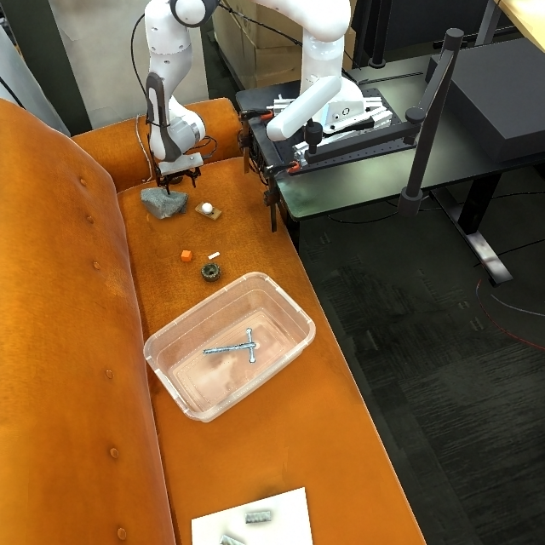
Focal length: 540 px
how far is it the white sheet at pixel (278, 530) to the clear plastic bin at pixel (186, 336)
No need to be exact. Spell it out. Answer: Two feet
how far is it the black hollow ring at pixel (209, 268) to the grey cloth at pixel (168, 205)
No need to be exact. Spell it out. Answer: One foot
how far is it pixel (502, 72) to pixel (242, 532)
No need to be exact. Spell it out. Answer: Five feet
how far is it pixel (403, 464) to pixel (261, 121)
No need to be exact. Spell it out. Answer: Four feet
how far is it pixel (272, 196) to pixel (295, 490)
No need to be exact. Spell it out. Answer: Three feet
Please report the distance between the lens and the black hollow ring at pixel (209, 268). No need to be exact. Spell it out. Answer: Six feet
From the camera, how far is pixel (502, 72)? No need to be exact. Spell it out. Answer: Six feet
